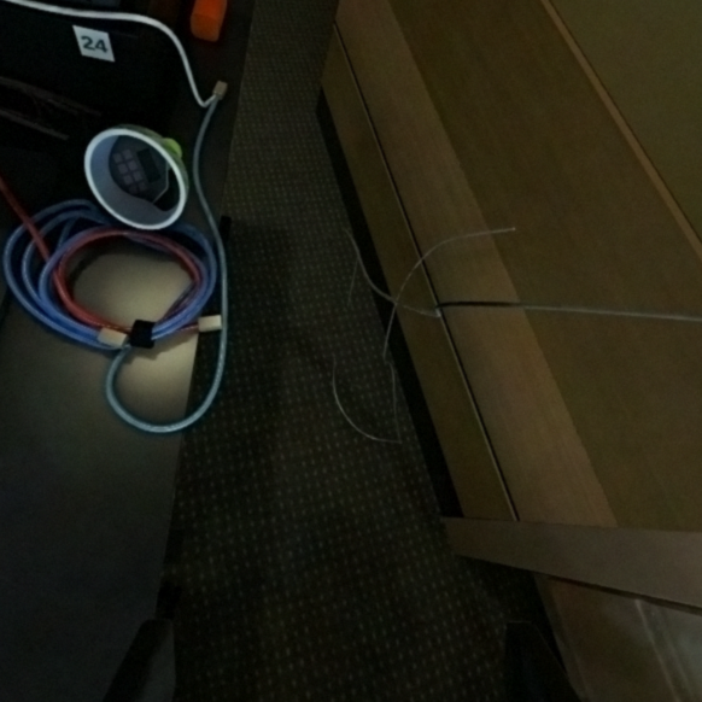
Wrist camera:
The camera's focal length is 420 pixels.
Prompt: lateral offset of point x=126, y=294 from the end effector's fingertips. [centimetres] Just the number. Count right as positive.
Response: -19.0

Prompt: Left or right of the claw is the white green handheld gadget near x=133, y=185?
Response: left

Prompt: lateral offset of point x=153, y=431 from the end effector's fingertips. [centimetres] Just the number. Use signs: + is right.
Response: -14.7

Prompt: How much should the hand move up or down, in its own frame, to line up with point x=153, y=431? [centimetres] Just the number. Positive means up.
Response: -2.7

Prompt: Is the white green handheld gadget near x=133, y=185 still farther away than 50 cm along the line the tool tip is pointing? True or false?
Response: false

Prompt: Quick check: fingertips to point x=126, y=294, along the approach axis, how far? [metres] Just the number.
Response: 0.279

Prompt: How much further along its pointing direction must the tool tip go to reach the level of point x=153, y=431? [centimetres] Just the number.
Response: 22.5

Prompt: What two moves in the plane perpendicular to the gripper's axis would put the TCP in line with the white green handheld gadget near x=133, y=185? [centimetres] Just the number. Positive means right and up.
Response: (-19.2, 18.9)

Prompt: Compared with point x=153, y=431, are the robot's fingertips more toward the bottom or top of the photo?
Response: bottom

